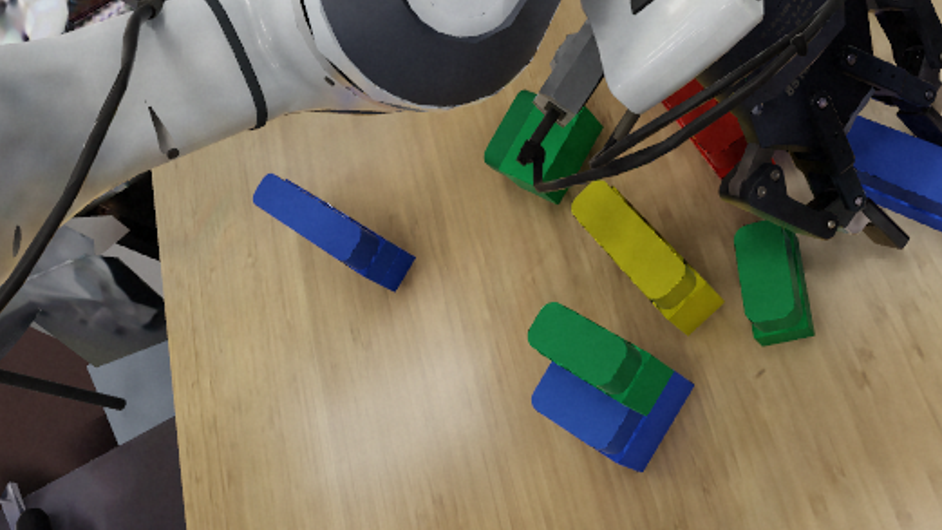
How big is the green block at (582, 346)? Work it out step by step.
Physical span ~ 8.5 cm
Opposite edges: (535, 318), (661, 394)
Span in the image = sqrt((661 - 535)**2 + (394 - 318)**2) = 147 px
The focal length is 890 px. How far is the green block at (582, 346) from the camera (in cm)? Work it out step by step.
Distance from the camera = focal length * physical span / span in the image = 890 * 8.5 / 147 = 51.5 cm
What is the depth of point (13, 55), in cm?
34.9
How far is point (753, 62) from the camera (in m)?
0.339
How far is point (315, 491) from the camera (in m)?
0.664
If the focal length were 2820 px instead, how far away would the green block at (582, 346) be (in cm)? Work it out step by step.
Distance from the camera = focal length * physical span / span in the image = 2820 * 8.5 / 147 = 163.1 cm
